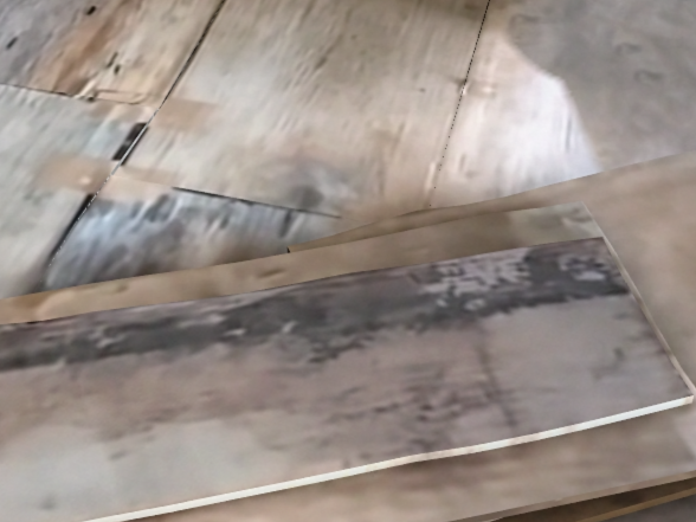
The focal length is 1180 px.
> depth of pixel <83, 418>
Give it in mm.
265 mm
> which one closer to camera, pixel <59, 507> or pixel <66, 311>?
pixel <59, 507>
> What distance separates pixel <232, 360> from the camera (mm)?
276 mm
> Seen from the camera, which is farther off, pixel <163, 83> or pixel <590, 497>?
pixel <163, 83>
